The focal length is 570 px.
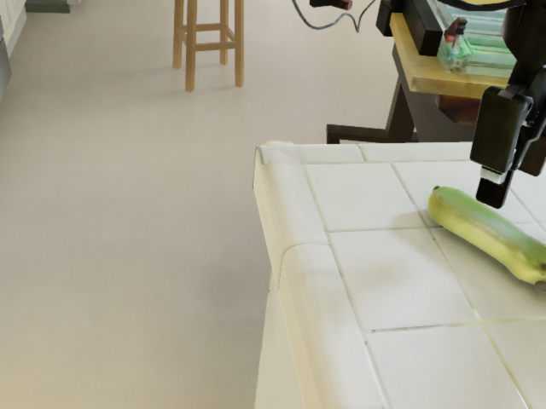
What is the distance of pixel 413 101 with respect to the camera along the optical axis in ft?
5.268

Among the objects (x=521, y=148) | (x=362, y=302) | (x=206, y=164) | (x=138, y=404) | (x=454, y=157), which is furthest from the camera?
(x=206, y=164)

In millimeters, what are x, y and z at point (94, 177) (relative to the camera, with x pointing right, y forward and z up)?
(-647, 2048, 97)

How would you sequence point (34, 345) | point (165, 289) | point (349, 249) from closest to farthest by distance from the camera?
point (349, 249)
point (34, 345)
point (165, 289)

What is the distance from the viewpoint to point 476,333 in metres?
0.426

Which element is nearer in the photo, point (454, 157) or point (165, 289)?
point (454, 157)

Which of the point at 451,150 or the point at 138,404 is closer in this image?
the point at 451,150

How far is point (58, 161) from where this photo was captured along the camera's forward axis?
2.105m

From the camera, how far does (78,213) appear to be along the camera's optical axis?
1.889 meters

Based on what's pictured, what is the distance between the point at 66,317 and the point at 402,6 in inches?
45.93

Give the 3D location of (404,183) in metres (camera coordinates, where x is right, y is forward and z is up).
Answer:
(0.133, 0.571, 0.021)

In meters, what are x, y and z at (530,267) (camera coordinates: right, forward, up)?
(0.209, 0.460, -0.052)

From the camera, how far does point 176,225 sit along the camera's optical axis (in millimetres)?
1886

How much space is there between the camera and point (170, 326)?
1558 millimetres

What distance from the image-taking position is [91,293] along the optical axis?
63.98 inches

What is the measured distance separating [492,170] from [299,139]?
1.974 metres

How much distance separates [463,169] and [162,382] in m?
1.067

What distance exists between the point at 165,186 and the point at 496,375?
1747 millimetres

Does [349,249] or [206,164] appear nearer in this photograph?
[349,249]

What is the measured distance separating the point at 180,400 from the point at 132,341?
22.3 centimetres

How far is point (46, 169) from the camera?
2062 millimetres

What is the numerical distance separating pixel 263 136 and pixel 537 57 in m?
2.009

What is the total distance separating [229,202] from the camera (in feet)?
6.584
